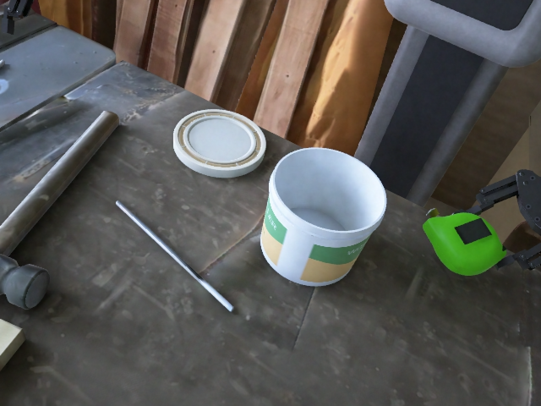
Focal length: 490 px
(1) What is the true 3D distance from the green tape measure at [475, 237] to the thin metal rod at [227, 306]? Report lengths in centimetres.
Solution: That's roughly 25.3 cm.
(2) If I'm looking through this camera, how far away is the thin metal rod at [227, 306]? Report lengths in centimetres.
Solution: 44.8 cm.
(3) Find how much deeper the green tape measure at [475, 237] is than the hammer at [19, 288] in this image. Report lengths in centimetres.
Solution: Estimated 9.1 cm.
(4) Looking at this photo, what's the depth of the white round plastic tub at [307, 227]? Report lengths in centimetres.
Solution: Its depth is about 42.1 cm.
